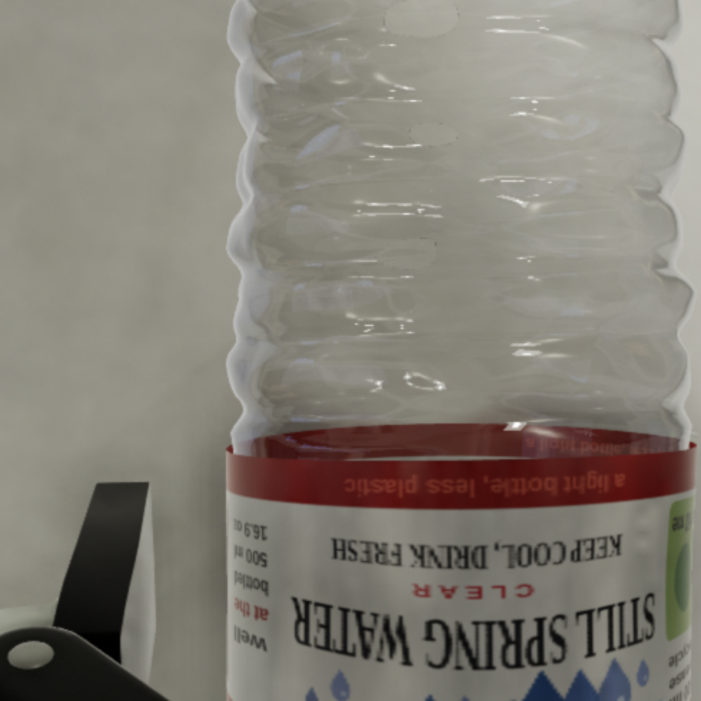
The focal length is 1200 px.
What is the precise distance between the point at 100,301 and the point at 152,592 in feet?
0.201

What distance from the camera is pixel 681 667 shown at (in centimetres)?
15.6

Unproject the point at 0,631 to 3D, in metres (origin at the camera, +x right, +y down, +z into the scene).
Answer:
(-0.036, 0.029, 0.123)

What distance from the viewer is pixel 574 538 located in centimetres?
14.2

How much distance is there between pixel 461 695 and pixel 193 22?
0.117m

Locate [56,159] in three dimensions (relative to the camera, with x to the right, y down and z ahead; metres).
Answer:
(-0.048, -0.031, 0.196)

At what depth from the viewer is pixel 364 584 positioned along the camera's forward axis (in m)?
0.142

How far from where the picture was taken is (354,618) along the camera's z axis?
0.469 ft

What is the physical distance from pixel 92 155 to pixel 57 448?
0.049 m

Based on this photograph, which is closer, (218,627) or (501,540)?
(501,540)

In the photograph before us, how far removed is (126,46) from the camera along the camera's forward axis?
0.196 metres

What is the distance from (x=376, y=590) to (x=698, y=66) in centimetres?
11.4

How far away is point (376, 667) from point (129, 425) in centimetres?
7.3

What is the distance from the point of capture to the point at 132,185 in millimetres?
197

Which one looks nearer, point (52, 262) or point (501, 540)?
point (501, 540)

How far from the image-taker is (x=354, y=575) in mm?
143

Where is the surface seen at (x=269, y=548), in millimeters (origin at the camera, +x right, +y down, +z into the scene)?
(-10, 25, 152)

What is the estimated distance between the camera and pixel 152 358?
19.8 centimetres

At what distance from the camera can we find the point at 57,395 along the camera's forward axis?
0.646ft

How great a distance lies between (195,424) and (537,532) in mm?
76
